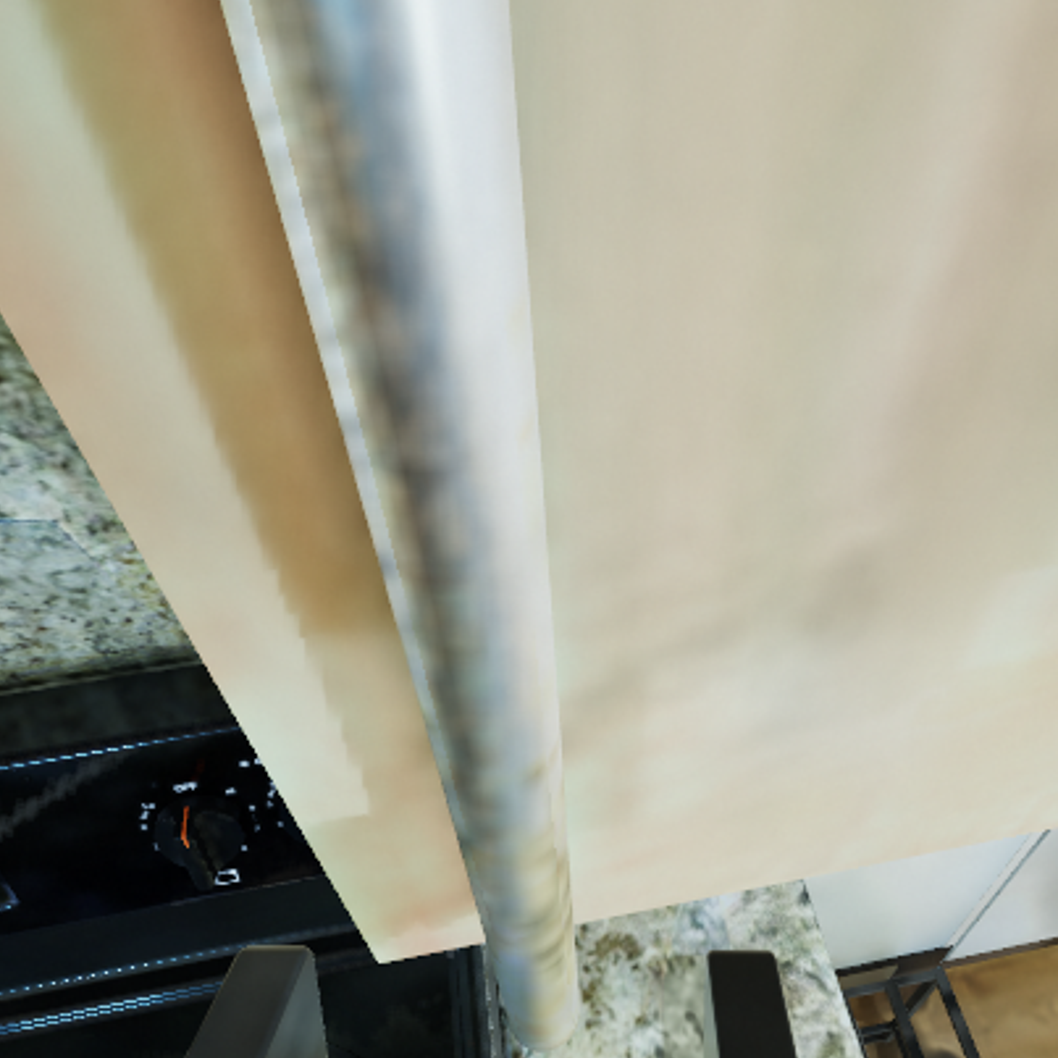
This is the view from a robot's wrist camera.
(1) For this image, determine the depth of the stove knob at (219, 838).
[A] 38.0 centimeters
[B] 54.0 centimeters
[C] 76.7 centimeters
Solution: B
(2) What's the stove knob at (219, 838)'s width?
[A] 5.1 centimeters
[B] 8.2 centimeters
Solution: A
